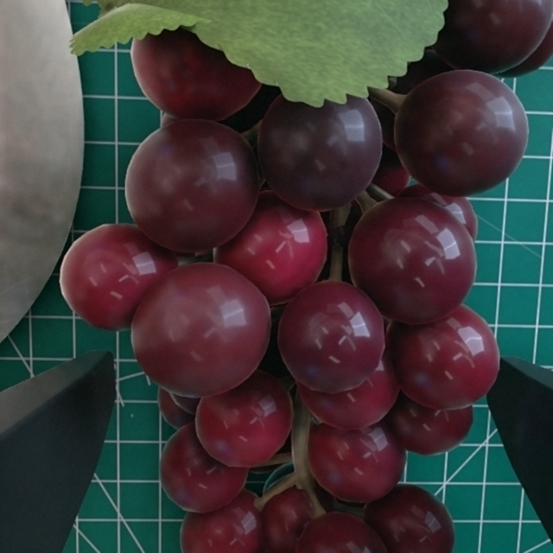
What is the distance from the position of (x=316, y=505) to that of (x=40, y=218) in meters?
0.079

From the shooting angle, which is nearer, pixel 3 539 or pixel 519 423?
pixel 3 539

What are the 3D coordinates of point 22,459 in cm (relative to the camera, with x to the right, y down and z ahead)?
(-3.3, 2.4, 7.2)

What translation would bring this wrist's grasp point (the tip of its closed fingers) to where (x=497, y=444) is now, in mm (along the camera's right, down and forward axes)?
(49, 21, 26)

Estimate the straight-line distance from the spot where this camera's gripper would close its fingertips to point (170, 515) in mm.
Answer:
55

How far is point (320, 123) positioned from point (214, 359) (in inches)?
1.30

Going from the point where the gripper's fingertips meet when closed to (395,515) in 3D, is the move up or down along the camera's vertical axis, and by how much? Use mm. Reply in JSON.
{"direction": "down", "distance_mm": 22}

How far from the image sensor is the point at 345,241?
0.289 feet

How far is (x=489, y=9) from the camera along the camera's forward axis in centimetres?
7.1

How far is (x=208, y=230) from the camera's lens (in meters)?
0.073

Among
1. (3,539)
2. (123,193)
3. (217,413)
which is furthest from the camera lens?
(123,193)

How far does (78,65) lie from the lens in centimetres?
12.1

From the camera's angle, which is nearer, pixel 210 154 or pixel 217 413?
pixel 210 154

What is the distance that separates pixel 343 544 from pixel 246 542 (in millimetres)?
20

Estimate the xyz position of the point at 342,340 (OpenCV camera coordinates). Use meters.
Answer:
(0.009, 0.008, 0.074)

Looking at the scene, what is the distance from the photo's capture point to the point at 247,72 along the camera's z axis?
7.2cm

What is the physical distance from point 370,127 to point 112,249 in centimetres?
3.8

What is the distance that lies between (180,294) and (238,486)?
0.153ft

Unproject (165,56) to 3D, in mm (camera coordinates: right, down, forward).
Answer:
(-14, -27, 69)

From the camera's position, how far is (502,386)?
0.105 metres

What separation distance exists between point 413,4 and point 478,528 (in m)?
0.127

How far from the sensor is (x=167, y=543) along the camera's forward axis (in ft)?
0.448

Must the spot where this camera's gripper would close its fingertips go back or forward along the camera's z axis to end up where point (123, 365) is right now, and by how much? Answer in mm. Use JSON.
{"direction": "forward", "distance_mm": 20}

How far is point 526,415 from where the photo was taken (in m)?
0.096

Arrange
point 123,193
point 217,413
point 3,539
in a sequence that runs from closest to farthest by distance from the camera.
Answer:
1. point 3,539
2. point 217,413
3. point 123,193

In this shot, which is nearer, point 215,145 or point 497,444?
point 215,145

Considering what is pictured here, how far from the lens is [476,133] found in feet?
0.233
